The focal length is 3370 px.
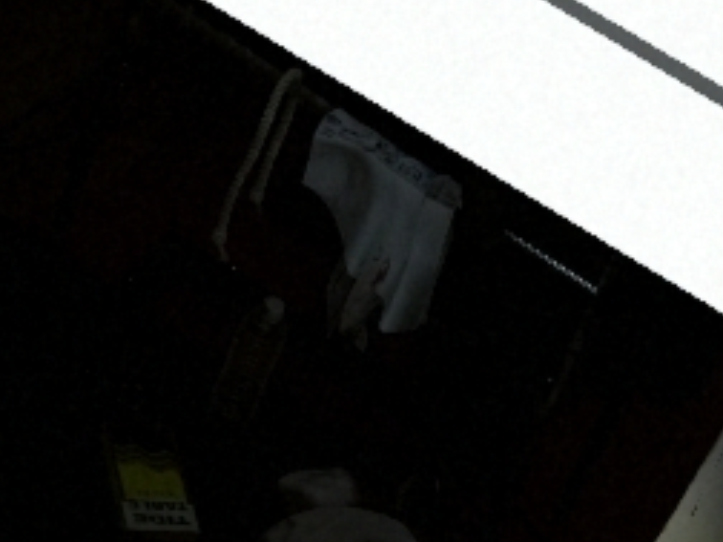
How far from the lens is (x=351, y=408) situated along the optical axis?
5.025 meters

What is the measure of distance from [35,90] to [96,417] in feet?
1.998

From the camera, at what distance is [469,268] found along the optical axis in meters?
4.114

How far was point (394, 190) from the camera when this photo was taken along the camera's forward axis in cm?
406.2

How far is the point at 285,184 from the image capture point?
5.142m

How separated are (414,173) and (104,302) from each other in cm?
51.7

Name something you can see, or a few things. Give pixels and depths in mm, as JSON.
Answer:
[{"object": "book", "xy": [142, 488], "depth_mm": 4081}, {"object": "clothes rack", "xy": [566, 368], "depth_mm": 4055}, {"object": "clear bottle", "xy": [262, 354], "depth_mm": 4151}, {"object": "white patterned cloth", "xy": [400, 242], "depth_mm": 4096}]

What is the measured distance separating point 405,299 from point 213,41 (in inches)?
15.54

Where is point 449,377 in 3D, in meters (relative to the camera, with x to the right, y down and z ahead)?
(0.109, 0.133, 4.219)

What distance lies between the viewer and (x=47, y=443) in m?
4.113

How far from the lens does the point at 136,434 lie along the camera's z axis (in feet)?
13.607

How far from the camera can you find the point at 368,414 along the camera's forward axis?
5028 mm

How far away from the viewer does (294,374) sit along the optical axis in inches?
198.43

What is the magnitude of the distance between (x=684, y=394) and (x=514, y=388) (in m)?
0.208

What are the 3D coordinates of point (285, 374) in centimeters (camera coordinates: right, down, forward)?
(-11.4, 15.4, 503.4)
